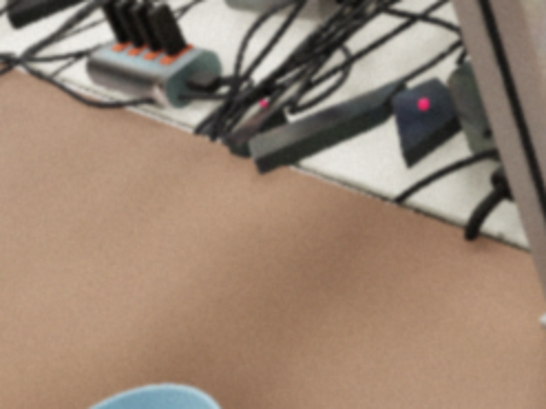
**Depth of the hub seen at x=133, y=69 from the viewer? Give it in m. Digits only.**
0.973

**Depth of the point at x=180, y=321 from the viewer? Give it in m. Digits only.**
0.753

**Depth of the point at x=315, y=45 from the viewer? Give it in m. Digits only.**
0.907

**Depth of the point at x=507, y=248 from the viewer? Give it in m. Digits only.**
0.700

